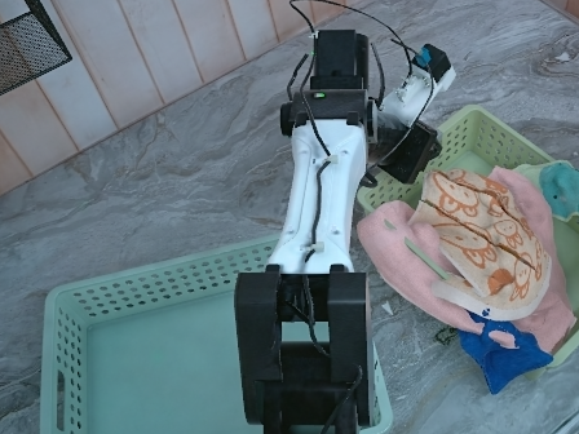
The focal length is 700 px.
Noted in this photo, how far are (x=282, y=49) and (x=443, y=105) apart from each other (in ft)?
0.932

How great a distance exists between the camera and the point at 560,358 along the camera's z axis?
0.678m

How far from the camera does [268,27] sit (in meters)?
1.115

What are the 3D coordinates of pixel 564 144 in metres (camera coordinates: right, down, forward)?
(0.379, -0.101, 0.932)

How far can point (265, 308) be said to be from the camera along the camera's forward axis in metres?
0.482

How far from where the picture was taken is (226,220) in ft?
3.103

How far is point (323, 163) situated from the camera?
57.2 centimetres

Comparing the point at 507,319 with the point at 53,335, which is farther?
the point at 53,335

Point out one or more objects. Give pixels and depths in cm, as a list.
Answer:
- pink towel (380, 237): 76.6 cm
- empty mint green basket (182, 412): 80.1 cm
- cream towel (482, 255): 72.4 cm
- blue towel (493, 361): 72.0 cm

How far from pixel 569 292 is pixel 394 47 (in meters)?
0.490

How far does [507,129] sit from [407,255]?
0.708 feet

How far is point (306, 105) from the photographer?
2.000 feet

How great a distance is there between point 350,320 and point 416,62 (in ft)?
1.271

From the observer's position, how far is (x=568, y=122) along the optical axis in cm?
95.3

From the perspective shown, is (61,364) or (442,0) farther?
(442,0)

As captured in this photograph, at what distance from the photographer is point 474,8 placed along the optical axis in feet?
3.667

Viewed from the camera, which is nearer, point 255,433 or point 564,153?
point 255,433

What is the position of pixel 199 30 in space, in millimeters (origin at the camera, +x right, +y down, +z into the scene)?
(-130, -275, 1049)
